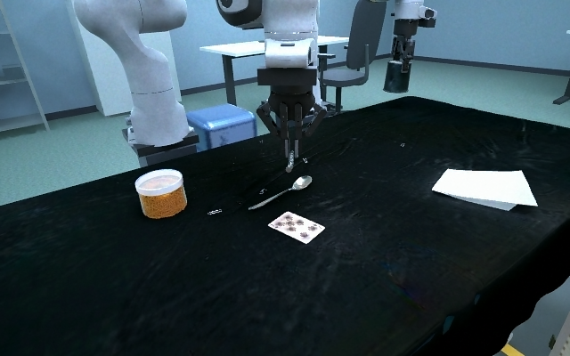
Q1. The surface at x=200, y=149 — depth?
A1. roughly 1178 millimetres

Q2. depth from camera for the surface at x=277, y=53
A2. roughly 487 millimetres

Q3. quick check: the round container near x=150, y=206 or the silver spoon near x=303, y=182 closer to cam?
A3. the round container

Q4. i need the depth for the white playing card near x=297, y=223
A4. roughly 593 millimetres

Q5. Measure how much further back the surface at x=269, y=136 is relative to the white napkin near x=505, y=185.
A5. roughly 348 millimetres

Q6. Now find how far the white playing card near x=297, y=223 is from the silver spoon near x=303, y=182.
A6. roughly 149 millimetres

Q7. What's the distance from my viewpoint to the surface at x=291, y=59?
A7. roughly 485 millimetres

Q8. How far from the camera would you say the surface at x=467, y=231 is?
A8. roughly 557 millimetres

